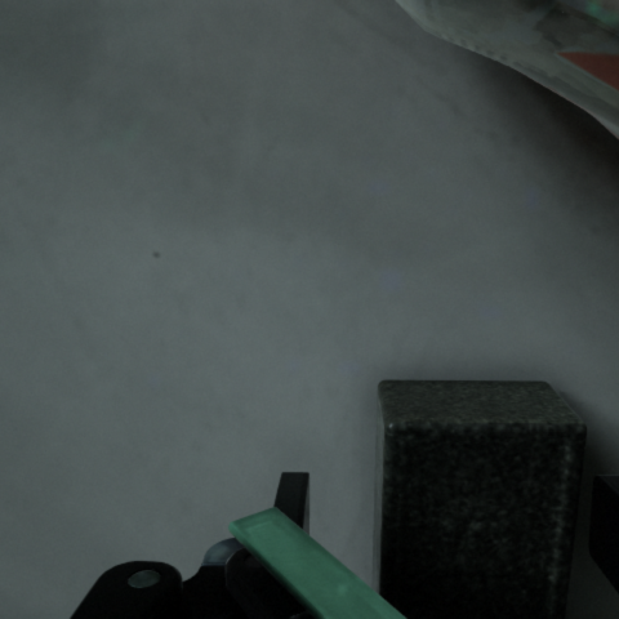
Determine whether the gripper is lined up with the point at (185, 129) to a tolerance of 4.7 centimetres. True or false?
false
To point the jaws dead-on at the point at (404, 369), how much should they move horizontally and vertically in the tool frame? Give it in cm. A rough figure will do. Spell it out.
one centimetre left, then three centimetres up
whats the distance gripper tips -> the point at (493, 253)
Give it in cm. A rough figure will do. Spell it out.
seven centimetres
How far ahead, along the approach direction, is the point at (404, 369) from the gripper fingers? Give it in cm. A rough figure will do. Spell it out.
two centimetres
